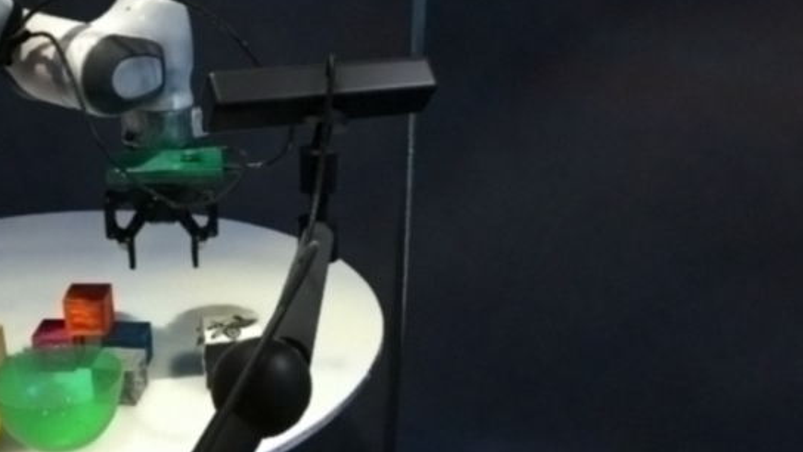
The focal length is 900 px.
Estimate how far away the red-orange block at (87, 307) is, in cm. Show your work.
Actual span ≈ 7.3 cm
Endpoints: (87, 283), (89, 335)
Span in pixels = √((89 - 87)² + (335 - 283)²) = 52 px
Depth = focal length × actual span / span in pixels = 900 × 7.3 / 52 = 126.3 cm
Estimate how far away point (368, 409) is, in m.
2.138
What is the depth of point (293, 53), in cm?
182.8
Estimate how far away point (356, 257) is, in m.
1.988
